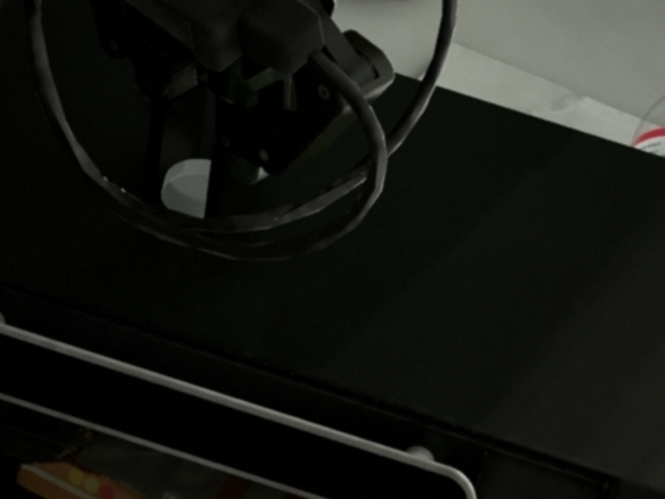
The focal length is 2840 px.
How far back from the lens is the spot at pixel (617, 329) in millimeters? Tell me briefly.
It's 1013 mm away.
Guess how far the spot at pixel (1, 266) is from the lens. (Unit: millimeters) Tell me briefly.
It's 975 mm away.
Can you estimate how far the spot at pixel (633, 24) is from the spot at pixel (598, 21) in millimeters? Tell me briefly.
21 mm or so.
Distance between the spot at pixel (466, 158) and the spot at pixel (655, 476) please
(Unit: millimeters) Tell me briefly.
Around 180 mm.
